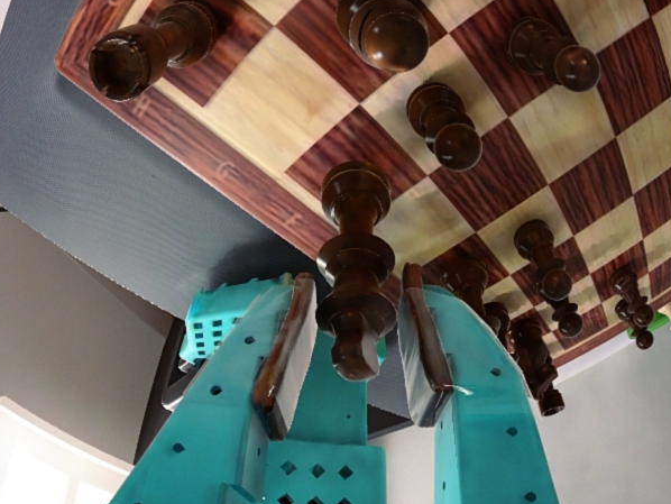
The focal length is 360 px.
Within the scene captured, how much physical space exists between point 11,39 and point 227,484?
17.1 centimetres

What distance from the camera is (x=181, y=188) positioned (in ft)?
0.460

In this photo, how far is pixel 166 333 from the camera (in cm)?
136.0

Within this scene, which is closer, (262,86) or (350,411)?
(262,86)

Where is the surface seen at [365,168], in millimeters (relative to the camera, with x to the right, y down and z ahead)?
(8, -21, 91)

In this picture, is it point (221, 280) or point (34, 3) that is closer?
point (34, 3)

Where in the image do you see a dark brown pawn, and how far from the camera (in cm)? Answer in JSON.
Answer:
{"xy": [434, 99], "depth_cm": 8.1}

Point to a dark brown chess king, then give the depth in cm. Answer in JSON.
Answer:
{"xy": [346, 256], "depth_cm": 7.1}

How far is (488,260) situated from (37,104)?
19.6cm

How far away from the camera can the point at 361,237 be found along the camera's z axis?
7.2cm

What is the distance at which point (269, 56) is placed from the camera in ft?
0.267

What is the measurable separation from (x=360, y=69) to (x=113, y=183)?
4.62 inches

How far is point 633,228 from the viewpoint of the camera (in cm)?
11.6

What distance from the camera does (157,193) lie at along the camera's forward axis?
14.2 centimetres

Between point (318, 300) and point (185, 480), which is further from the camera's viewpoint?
point (318, 300)

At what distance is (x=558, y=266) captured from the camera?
0.102m

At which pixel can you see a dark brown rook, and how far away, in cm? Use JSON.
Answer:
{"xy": [116, 57], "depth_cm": 5.1}

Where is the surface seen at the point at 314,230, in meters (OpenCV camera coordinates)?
(-0.007, -0.007, 0.120)

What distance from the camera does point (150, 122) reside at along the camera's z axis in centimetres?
9.2

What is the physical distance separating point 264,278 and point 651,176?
0.582 feet
